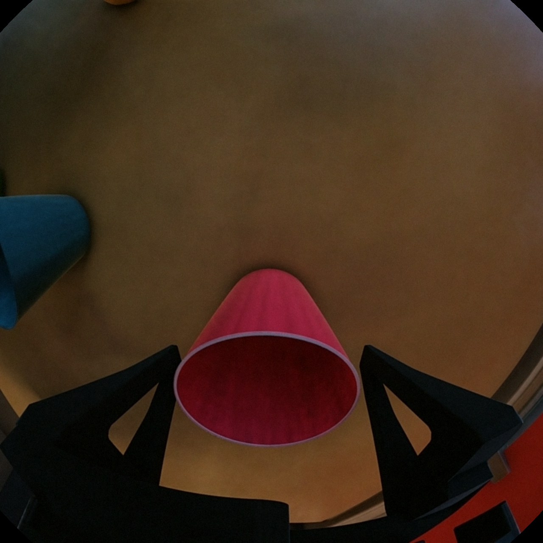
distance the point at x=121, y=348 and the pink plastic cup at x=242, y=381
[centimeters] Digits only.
13.0
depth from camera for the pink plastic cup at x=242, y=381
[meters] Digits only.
0.141
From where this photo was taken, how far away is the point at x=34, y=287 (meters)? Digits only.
0.092
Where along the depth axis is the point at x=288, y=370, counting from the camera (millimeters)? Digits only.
150
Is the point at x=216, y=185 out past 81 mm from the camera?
yes
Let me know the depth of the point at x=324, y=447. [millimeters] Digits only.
254
